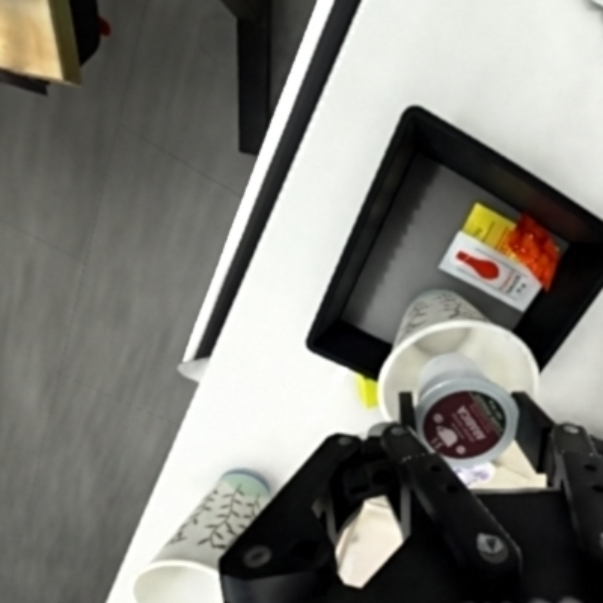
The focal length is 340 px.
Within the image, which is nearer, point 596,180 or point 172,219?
point 596,180

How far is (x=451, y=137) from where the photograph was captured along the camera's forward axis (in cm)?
20.2

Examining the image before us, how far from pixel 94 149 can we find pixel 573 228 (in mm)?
1331

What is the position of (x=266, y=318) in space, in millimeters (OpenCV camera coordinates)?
(-17, 23, 323)

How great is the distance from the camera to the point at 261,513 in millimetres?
83

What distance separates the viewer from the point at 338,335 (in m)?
0.28

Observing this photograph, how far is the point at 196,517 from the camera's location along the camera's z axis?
31.3 cm

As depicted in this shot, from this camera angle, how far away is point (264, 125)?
1006mm

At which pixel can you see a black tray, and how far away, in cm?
(383,269), 28.0 cm

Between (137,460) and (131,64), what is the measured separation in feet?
4.51

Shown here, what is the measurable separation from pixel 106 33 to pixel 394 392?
57.9cm

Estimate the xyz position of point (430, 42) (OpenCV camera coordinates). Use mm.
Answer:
(95, -164, 240)

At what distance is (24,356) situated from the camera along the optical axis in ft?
5.15

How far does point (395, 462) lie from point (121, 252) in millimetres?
1372

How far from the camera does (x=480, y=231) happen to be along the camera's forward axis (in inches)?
9.73

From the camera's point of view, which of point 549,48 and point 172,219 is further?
point 172,219

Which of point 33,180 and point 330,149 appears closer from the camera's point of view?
point 330,149

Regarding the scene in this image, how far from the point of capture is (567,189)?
22.8 cm
